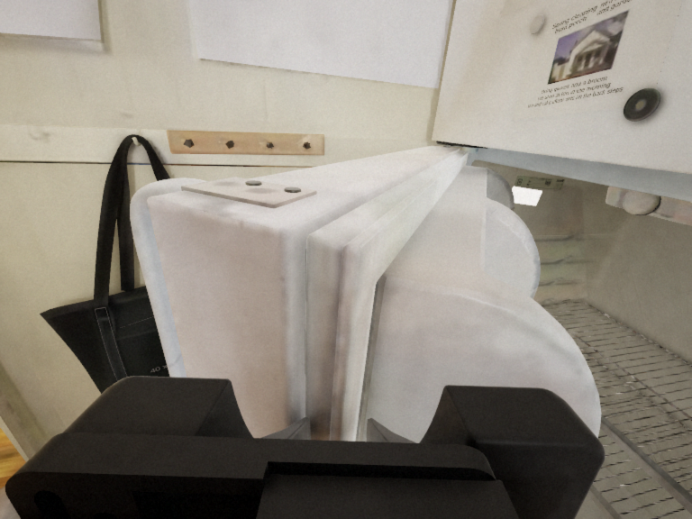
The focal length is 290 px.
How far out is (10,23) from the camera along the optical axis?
18.49 inches

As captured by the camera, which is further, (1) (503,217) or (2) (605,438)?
(2) (605,438)

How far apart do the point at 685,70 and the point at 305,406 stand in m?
0.42

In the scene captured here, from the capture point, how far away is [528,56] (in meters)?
0.42

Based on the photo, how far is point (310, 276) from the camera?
0.11 meters

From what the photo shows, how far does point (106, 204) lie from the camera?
0.57 metres

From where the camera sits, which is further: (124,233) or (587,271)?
(587,271)

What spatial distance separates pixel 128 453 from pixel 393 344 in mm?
125

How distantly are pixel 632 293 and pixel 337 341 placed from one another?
112.0 centimetres

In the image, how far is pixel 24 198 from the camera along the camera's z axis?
583 millimetres

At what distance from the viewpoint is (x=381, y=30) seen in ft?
1.96

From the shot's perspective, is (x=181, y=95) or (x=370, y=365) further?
(x=181, y=95)

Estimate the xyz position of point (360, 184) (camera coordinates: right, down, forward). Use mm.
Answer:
(9, -45, 174)

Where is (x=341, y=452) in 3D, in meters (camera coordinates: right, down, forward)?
(-0.001, 0.025, 0.037)

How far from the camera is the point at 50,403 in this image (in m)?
0.79

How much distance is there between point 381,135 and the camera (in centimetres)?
69.6

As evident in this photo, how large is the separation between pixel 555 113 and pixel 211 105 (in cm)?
60.4
